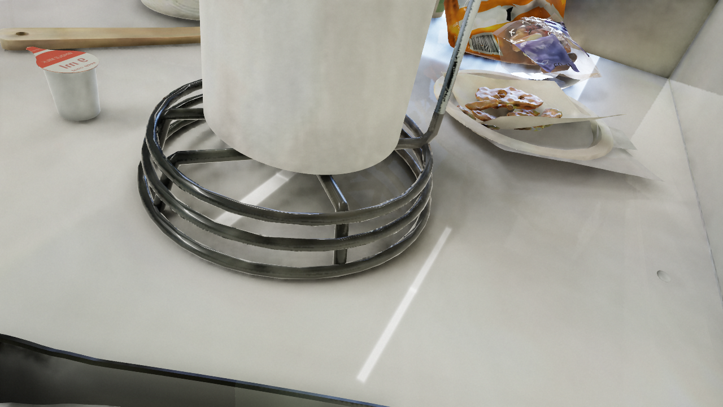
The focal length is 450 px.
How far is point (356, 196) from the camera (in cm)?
26.5
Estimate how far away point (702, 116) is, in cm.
40.6
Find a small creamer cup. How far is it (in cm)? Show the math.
Location: (77, 77)
Opposite edges: (62, 50), (64, 118)
Size in pixels = sqrt((64 - 62)^2 + (118 - 50)^2) = 68 px
True size ≈ 4.0 cm
Distance from the camera = focal length * true size / size in pixels = 450 * 4.0 / 68 = 26.5 cm
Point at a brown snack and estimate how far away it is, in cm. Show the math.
Location: (482, 95)
Opposite edges: (476, 92), (540, 98)
Size in pixels = sqrt((540 - 476)^2 + (98 - 92)^2) = 64 px
True size ≈ 5.7 cm
Distance from the camera = focal length * true size / size in pixels = 450 * 5.7 / 64 = 40.1 cm
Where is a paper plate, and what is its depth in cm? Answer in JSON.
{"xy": [604, 133], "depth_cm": 36.7}
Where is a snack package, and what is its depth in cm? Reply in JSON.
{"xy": [532, 49], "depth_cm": 45.9}
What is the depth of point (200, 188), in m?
0.194
